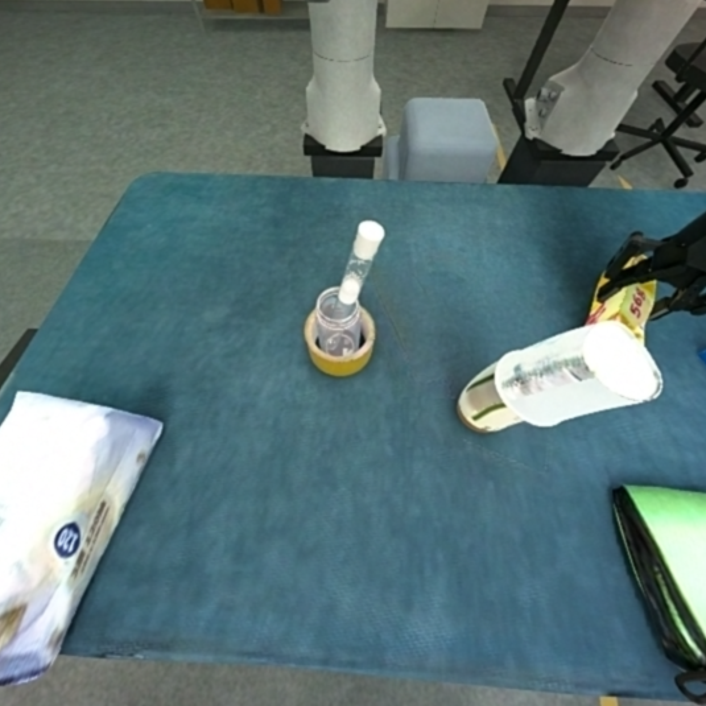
Measure the clear tube near (353,283) to the bottle near (473,412), straight line. Answer in centimeters. No need to be exact. Just the number.
20

Work out how far the bottle near (473,412) is from the camera's viewpoint. Answer in centimeters. No need to be exact. Just the number.
33

Checking: how far is the yellow tape roll near (354,360) from the spot at (211,193) in centimeters? No need to be exact. Just the number.
47

The clear tube near (353,283) or the yellow tape roll near (354,360), farther from camera?
yellow tape roll

What depth would a depth sensor at the camera report for the spot at (143,255) in centimeters? No need to be exact. Just the number.
47

Distance of the spot at (702,636) from camera < 51 centimeters?
yes

How much distance lies between the white cup near (543,379) and the spot at (111,362), point to point in centimeters? No need to be exact. Just the number.
52

distance from camera to the white cup near (543,379) in centimeters? No need to be exact. Just the number.
22

